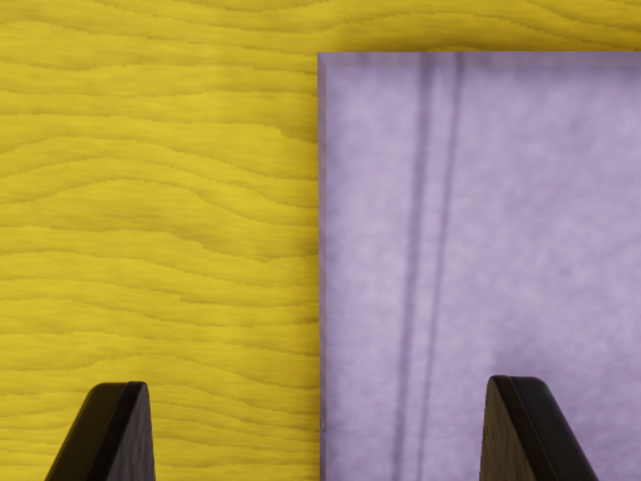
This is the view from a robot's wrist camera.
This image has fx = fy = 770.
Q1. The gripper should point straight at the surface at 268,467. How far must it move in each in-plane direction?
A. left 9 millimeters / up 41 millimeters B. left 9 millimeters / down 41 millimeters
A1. B

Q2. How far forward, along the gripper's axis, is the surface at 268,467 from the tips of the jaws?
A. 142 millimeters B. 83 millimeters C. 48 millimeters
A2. C

